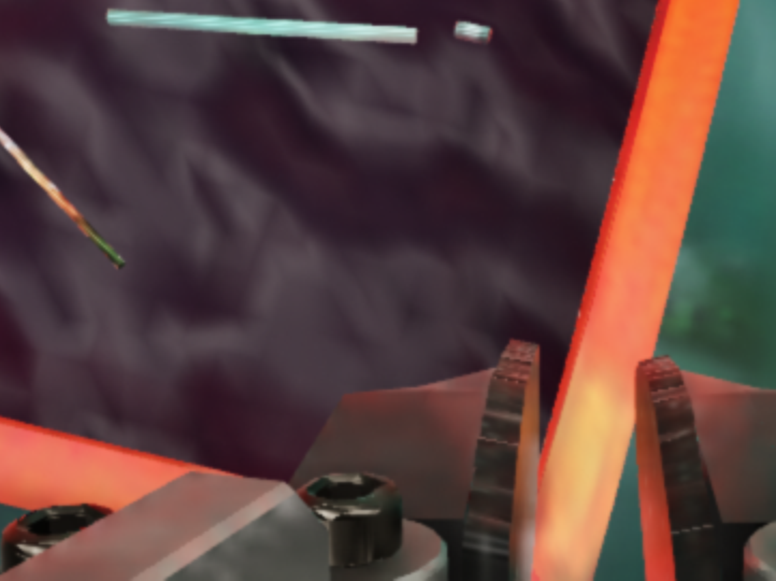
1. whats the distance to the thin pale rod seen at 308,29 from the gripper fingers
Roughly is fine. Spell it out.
eleven centimetres
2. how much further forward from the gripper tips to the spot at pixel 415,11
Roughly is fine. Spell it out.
ten centimetres
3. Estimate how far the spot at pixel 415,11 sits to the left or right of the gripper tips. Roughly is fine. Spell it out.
left: three centimetres
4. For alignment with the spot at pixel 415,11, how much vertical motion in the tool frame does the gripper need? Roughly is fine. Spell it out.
up: four centimetres
